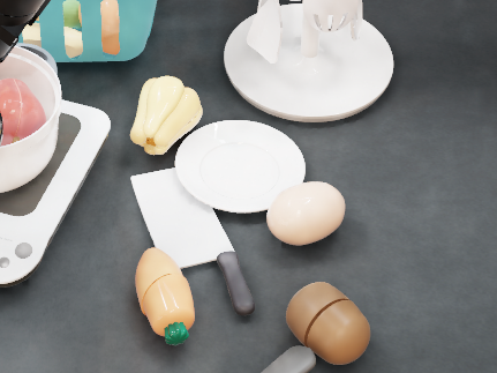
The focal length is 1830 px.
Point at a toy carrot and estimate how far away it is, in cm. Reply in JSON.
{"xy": [163, 292], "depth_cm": 127.2}
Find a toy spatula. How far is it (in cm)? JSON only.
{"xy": [268, 28], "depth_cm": 143.8}
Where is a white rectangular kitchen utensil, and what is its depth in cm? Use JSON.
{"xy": [162, 189], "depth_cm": 138.9}
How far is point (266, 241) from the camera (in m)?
1.354
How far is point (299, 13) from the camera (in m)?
1.534
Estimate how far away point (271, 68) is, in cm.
148.4
